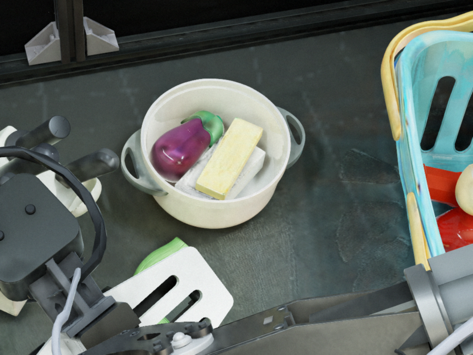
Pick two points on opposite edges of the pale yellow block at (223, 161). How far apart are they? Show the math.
Real size ≈ 4.2 cm
Edges: (209, 149), (247, 183)
Apparent size = √((247 − 209)² + (183 − 149)²) = 51 px
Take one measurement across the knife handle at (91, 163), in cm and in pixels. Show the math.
Real size ≈ 1.6 cm
Edges: (87, 154), (97, 176)
Apparent size = √((97 − 87)² + (176 − 154)²) = 24 px
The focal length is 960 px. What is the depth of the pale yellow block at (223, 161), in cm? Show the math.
Distance from the camera = focal length × real size ÷ apparent size = 960 × 4.2 ÷ 51 = 79.1 cm
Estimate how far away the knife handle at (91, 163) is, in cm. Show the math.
Distance from the camera = focal length × real size ÷ apparent size = 960 × 1.6 ÷ 24 = 64.0 cm
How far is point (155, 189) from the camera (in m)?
0.716
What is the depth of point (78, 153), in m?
0.781
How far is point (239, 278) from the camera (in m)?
0.736
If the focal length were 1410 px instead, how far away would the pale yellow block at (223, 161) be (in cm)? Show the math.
Distance from the camera = focal length × real size ÷ apparent size = 1410 × 4.2 ÷ 51 = 116.1 cm
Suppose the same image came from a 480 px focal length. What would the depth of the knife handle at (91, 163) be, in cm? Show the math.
Distance from the camera = focal length × real size ÷ apparent size = 480 × 1.6 ÷ 24 = 32.0 cm
